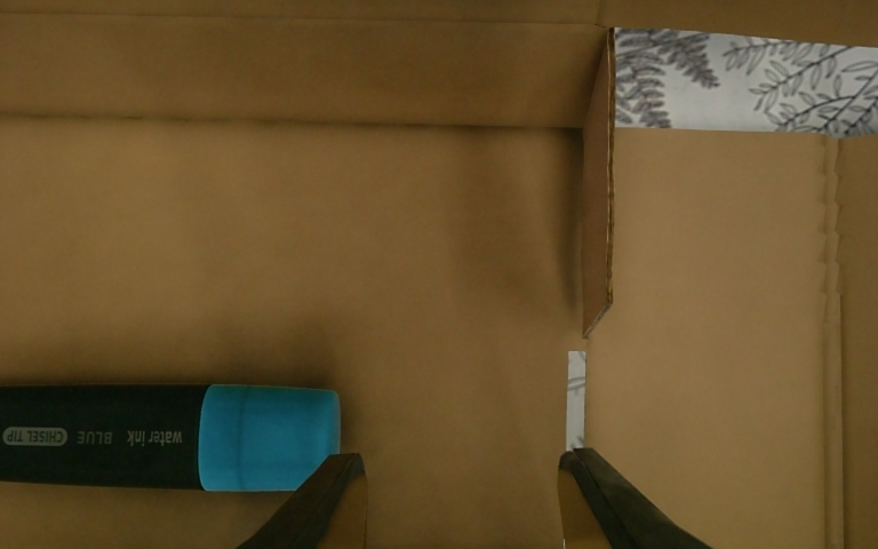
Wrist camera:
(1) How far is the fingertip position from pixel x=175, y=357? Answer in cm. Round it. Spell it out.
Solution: Thirteen centimetres
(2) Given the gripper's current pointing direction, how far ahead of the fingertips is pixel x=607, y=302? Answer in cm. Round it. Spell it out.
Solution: Four centimetres
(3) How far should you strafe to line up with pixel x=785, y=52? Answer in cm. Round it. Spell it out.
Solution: Right nine centimetres
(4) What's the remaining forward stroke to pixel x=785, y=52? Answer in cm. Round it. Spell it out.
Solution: Thirteen centimetres
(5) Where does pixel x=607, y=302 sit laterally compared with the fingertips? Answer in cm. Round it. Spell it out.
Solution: Right three centimetres
